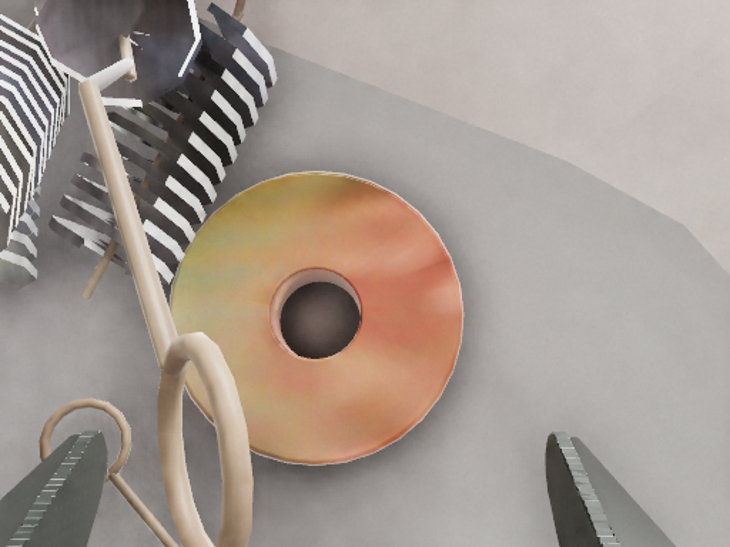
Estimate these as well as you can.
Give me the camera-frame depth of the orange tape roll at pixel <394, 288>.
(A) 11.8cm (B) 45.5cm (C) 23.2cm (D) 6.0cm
A

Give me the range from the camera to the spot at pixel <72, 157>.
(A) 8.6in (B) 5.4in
B

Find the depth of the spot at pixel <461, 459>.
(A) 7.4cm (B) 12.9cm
B

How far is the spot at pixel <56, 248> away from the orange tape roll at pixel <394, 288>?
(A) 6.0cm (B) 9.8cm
A

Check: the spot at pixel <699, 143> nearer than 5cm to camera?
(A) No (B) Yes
A

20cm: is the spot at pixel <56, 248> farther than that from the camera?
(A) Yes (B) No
B

